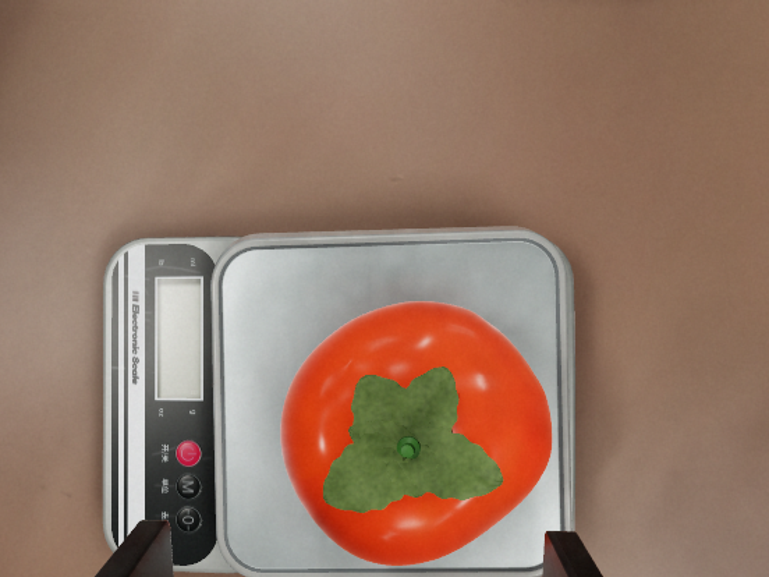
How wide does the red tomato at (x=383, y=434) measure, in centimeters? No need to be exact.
8cm
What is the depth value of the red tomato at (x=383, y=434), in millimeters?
190mm
